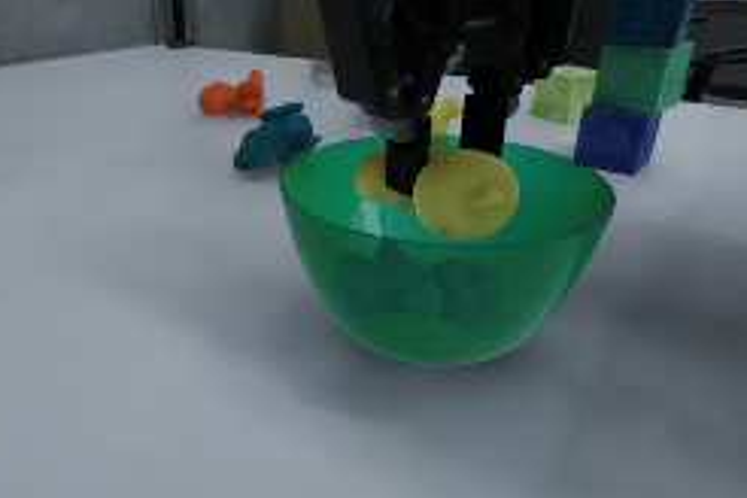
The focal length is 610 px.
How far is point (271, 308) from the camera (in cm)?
34.3
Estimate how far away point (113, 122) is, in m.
0.72
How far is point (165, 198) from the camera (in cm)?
49.8
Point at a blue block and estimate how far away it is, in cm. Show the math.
Pixel: (624, 141)
Edge pixels: (610, 172), (622, 109)
Size in pixels = √((622 − 610)² + (172 − 109)²) = 64 px
Physical size ≈ 5.5 cm
Depth = focal length × physical size / size in pixels = 610 × 5.5 / 64 = 52.4 cm
